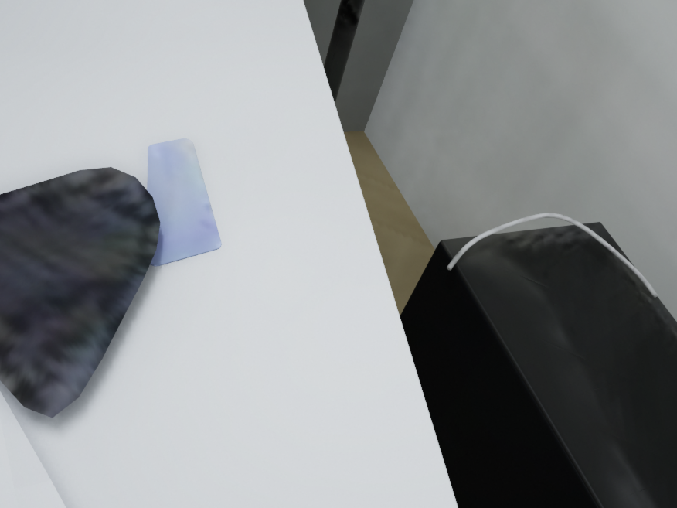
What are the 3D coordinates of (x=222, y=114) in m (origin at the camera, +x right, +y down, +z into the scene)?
(-0.065, -0.079, 0.440)

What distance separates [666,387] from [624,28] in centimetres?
53.8

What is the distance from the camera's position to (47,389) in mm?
285

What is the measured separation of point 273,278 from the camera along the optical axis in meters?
0.366

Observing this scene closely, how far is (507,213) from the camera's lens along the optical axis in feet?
4.225

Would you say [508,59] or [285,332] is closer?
[285,332]

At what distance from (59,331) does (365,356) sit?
5.10 inches

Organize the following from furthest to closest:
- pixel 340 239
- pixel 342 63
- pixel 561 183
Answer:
pixel 561 183 > pixel 342 63 > pixel 340 239

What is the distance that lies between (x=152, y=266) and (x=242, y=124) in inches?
4.75

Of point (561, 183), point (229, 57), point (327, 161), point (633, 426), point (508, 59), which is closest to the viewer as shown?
point (327, 161)

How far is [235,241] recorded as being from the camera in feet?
1.233

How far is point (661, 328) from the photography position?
0.783 meters

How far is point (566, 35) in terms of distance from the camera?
3.676 feet

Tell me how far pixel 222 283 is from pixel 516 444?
44.1cm

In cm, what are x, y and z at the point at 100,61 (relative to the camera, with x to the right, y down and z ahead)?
(-13.3, -10.8, 44.1)

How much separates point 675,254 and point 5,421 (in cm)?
90.9

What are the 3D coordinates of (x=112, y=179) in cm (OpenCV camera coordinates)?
(-10.4, -3.4, 36.0)

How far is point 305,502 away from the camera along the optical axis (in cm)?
29.4

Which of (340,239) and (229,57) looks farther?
(229,57)

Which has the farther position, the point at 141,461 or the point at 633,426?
the point at 633,426

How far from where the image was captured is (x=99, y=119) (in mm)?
408

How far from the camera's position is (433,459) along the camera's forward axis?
0.322m

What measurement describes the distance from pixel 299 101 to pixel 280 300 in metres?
0.159
